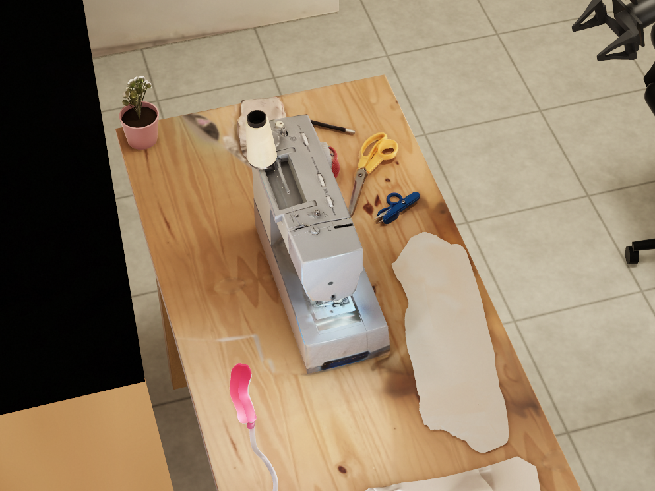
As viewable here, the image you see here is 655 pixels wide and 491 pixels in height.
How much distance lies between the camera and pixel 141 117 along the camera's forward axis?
3.049 metres

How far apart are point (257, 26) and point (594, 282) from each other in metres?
1.388

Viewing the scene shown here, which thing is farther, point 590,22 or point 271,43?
point 271,43

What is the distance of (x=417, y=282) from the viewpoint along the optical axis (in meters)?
2.823

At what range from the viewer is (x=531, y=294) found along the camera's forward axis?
3801mm

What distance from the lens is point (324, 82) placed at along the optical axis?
4.345 m

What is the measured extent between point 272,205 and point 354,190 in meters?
0.431

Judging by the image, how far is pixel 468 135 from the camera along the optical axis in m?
4.194

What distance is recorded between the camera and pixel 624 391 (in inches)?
141.56

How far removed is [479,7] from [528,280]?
1130mm

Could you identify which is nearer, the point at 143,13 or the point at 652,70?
the point at 652,70

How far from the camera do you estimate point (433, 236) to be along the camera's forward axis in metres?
2.904

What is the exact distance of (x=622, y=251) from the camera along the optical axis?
3899mm

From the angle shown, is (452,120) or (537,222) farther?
(452,120)

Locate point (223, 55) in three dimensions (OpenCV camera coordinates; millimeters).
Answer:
(-319, -584, 4424)

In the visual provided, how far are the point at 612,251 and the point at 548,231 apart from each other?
18.1 centimetres

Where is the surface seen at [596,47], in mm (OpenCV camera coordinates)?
(832, -614, 4449)
